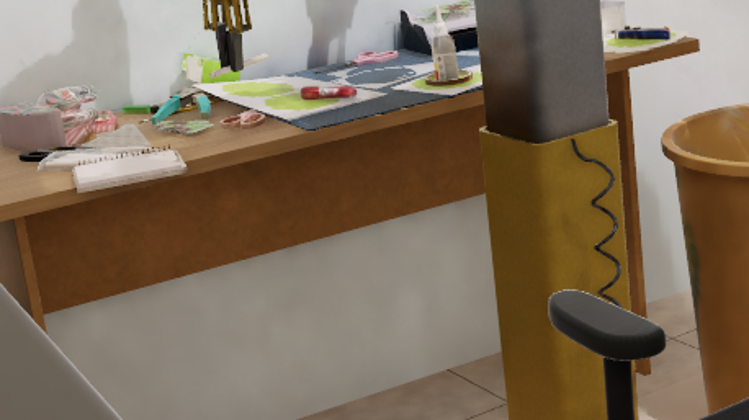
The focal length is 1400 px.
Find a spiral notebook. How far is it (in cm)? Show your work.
Position in the image: (97, 170)
Endpoints: (73, 178), (181, 158)
Apparent span = √((181 - 73)² + (178 - 158)²) = 110 px
Physical span ≈ 16.7 cm
Depth = focal length × physical span / apparent span = 1400 × 16.7 / 110 = 212.5 cm
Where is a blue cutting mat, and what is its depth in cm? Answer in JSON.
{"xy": [363, 111], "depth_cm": 240.1}
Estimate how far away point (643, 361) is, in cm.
295.0
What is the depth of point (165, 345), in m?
2.784
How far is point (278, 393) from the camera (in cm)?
292.2
